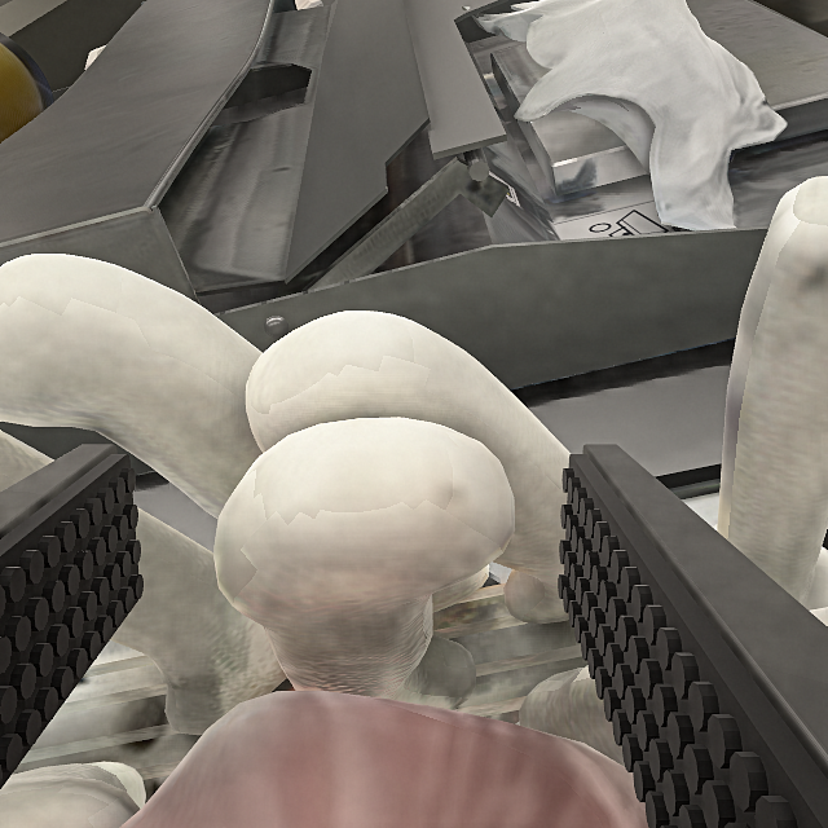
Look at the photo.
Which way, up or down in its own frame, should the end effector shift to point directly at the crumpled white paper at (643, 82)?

up

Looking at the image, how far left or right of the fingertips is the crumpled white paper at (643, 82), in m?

0.101 meters to the right

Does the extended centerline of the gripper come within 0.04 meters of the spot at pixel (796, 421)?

no

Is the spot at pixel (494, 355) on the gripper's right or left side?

right

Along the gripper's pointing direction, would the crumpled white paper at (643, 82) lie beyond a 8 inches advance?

yes

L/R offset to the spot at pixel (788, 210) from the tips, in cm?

6.0 centimeters to the right

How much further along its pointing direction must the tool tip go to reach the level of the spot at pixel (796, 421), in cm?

about 2.3 centimeters

